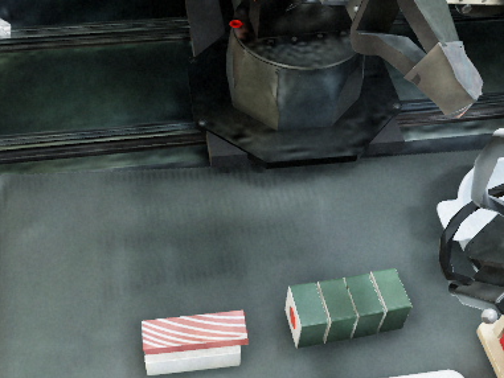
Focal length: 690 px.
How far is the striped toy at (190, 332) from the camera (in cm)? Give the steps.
Actual size ≈ 7.6 cm
Endpoints: (142, 338), (245, 327)
Apparent size = sqrt((245 - 142)^2 + (338 - 327)^2) = 104 px
Distance = focal length * actual size / apparent size = 690 * 7.6 / 104 = 50.4 cm
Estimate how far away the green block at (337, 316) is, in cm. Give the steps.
Actual size ≈ 4.9 cm
Endpoints: (333, 279), (341, 340)
Apparent size = sqrt((341 - 333)^2 + (340 - 279)^2) = 62 px
Distance = focal length * actual size / apparent size = 690 * 4.9 / 62 = 54.5 cm
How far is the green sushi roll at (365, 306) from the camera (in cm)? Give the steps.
Actual size ≈ 4.9 cm
Endpoints: (361, 273), (369, 335)
Apparent size = sqrt((369 - 361)^2 + (335 - 273)^2) = 63 px
Distance = focal length * actual size / apparent size = 690 * 4.9 / 63 = 53.7 cm
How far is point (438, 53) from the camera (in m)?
0.311
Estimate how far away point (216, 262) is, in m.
0.591
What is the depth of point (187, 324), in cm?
51.4
